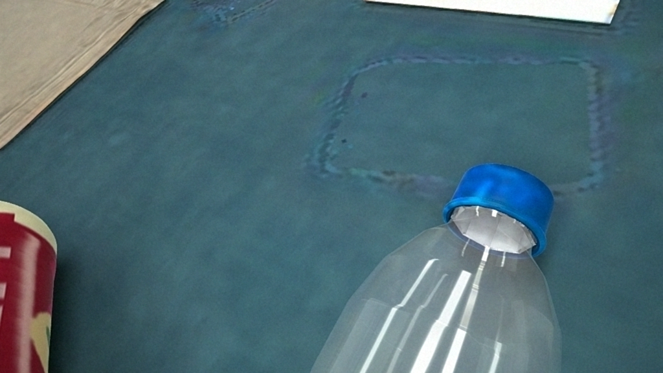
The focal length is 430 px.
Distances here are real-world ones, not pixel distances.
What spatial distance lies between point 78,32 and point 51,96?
3.19 inches

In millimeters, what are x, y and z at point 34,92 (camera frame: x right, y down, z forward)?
(-228, -72, 328)

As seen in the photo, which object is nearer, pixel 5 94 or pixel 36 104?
pixel 36 104

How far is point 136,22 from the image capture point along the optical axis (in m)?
0.350

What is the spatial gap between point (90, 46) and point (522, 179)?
350mm

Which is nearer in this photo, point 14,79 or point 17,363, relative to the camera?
point 17,363

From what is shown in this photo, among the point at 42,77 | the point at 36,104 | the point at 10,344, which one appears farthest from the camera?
the point at 42,77

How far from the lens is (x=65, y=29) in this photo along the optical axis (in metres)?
0.374

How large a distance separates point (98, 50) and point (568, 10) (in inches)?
13.01

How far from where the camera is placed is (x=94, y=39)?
0.350 meters

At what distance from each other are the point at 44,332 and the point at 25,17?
36.9 cm

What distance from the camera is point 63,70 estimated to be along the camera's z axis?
1.101ft

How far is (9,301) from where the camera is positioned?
16.4 cm

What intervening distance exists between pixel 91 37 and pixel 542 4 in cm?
33.6

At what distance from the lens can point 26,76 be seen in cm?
34.4

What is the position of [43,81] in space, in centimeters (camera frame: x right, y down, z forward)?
(-22.4, -8.2, 33.3)

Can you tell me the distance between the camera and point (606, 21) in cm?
22.0

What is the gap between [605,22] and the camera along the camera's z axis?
0.720ft

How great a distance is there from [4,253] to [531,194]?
7.92 inches

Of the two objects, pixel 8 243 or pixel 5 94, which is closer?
pixel 8 243

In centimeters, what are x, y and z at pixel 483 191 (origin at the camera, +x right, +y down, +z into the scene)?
(4.7, 0.1, 13.1)

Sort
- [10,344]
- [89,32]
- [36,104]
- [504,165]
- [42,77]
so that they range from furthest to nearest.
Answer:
[89,32]
[42,77]
[36,104]
[10,344]
[504,165]

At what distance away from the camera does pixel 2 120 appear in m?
0.316
